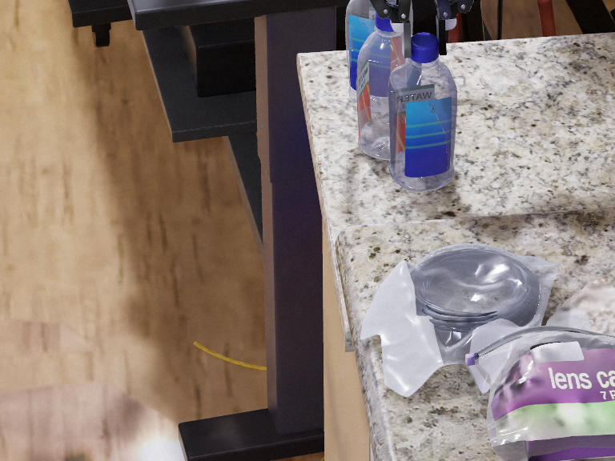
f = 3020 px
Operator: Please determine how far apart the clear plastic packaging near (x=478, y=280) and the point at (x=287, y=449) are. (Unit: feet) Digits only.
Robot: 3.9
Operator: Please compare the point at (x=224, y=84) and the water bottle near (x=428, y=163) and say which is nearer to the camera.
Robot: water bottle near (x=428, y=163)
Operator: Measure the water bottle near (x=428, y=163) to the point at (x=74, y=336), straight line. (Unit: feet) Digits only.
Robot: 4.3
